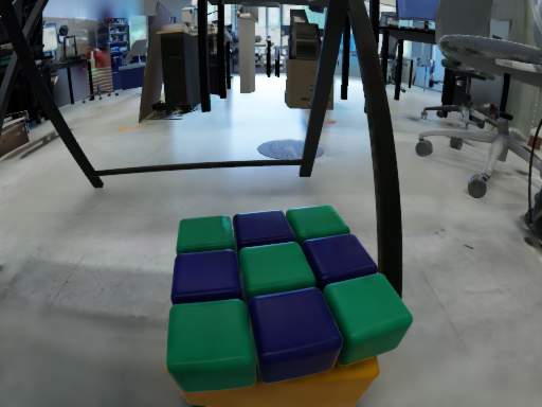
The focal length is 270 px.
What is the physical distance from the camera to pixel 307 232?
27.3 cm

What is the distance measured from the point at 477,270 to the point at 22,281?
848mm

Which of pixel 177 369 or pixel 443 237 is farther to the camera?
pixel 443 237

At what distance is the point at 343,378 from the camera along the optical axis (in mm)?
179

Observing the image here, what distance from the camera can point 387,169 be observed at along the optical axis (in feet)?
1.047

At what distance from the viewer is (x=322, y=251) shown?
246 mm

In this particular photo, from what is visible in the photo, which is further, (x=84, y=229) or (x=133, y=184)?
(x=133, y=184)

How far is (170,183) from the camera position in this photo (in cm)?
70.1

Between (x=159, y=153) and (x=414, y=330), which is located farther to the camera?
(x=159, y=153)

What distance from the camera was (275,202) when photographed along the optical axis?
612mm

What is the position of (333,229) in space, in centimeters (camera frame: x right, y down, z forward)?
(6.6, 2.7, 27.8)

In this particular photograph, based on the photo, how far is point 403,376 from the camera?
0.247 meters

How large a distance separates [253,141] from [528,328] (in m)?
1.019

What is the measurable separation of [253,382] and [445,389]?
0.241 metres

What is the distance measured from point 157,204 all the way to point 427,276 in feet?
1.913

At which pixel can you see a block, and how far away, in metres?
[330, 328], 0.171 metres

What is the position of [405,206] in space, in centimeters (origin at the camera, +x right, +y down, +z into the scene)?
(32.6, 0.6, 60.3)

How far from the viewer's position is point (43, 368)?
0.719ft
